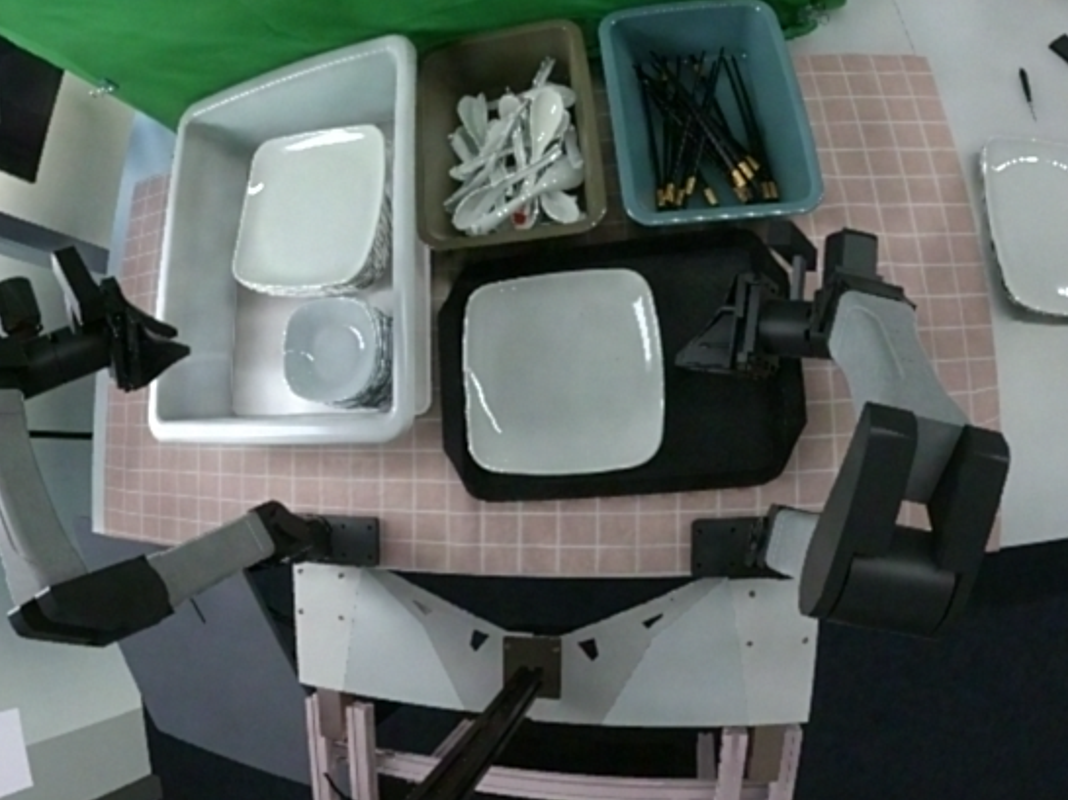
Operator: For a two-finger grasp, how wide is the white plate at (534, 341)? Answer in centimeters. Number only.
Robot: 24.0
